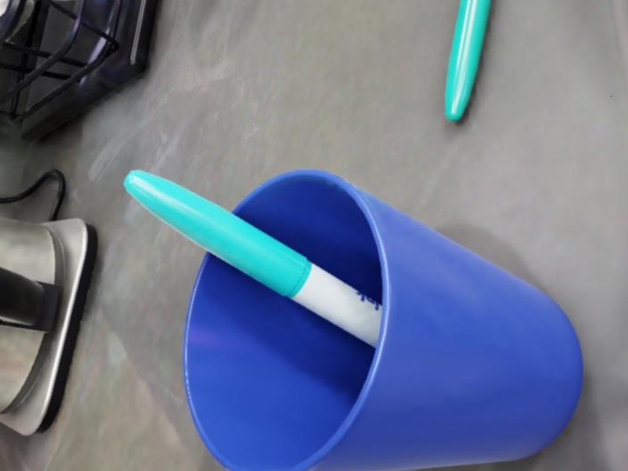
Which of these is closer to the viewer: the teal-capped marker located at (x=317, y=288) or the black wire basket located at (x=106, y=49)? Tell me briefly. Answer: It looks like the teal-capped marker is nearer.
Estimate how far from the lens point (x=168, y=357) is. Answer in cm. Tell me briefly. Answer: 37.7 cm.
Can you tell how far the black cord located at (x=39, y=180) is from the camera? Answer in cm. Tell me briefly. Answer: 61.9 cm.
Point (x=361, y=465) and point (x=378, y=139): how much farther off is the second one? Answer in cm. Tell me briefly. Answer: 15.0 cm, approximately.
